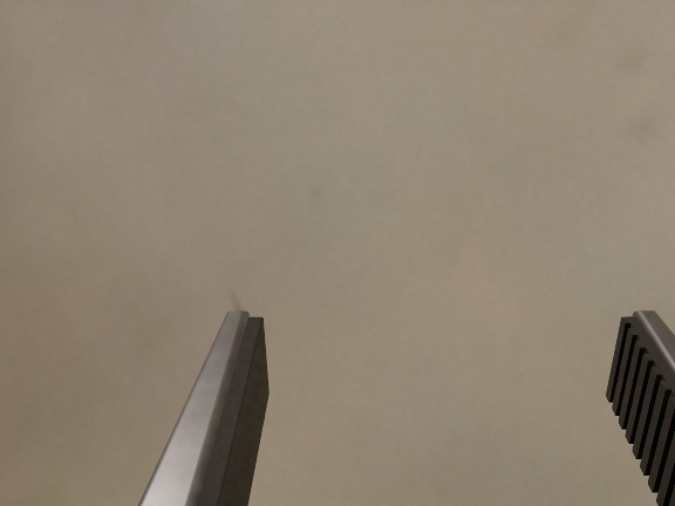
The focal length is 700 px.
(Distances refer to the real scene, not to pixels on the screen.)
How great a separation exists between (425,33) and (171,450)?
0.925 ft

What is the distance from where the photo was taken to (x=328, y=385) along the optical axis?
338mm

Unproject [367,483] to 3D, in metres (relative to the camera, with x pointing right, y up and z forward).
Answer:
(0.014, -0.109, 0.331)

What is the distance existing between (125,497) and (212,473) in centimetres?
27.8

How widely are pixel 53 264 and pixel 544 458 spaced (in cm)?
26.4

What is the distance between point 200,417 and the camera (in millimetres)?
114

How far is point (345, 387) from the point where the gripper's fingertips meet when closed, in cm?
18.7

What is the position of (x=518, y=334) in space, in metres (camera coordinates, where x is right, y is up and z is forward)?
(0.085, -0.038, 0.323)

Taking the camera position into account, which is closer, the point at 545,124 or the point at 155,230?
the point at 545,124

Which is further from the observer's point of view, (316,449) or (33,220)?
(33,220)

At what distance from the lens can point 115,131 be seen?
37.0 cm

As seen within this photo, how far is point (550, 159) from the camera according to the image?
0.327 m

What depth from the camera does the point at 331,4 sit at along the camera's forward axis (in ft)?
1.161

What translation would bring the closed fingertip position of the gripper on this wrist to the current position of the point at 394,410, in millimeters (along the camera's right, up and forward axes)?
(5, -59, 175)

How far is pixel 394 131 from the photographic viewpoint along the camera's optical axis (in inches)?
13.47

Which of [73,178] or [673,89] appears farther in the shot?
[73,178]

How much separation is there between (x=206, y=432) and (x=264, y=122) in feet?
0.862

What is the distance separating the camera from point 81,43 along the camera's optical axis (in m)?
0.379

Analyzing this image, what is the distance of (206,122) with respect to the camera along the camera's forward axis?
361mm

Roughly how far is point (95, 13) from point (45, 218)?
11.3cm

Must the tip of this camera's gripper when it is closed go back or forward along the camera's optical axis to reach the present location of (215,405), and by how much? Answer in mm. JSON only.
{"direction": "back", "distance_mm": 40}

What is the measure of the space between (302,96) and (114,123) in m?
0.102

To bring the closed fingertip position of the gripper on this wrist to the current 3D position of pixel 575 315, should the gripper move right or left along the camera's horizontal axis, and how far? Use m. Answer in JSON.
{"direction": "right", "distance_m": 0.088}

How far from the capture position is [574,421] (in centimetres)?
31.5

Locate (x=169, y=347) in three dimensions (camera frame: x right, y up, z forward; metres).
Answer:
(-0.084, -0.047, 0.355)
